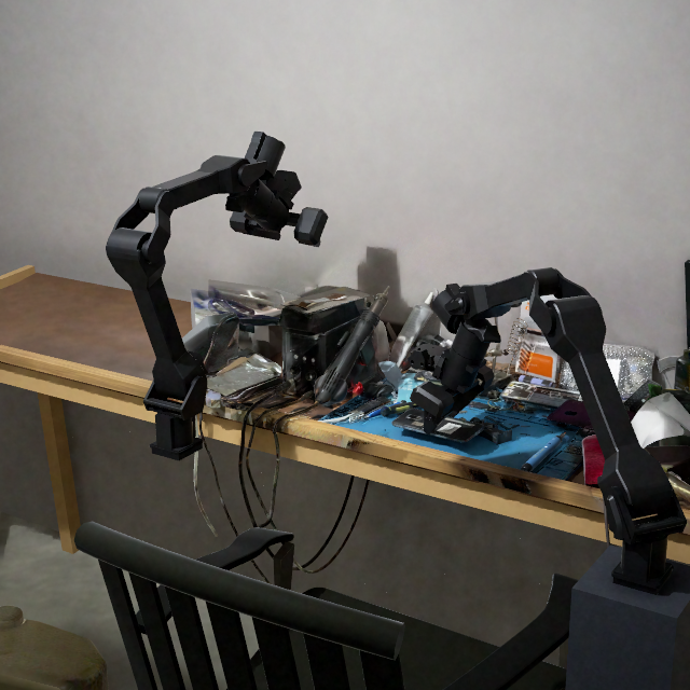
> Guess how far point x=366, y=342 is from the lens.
About 2.13 metres.
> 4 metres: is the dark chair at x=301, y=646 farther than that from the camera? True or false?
False.
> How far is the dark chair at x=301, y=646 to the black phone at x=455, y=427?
About 0.46 metres.
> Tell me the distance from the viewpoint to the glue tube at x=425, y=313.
About 2.32 metres.
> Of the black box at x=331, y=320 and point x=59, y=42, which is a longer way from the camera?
Point x=59, y=42.
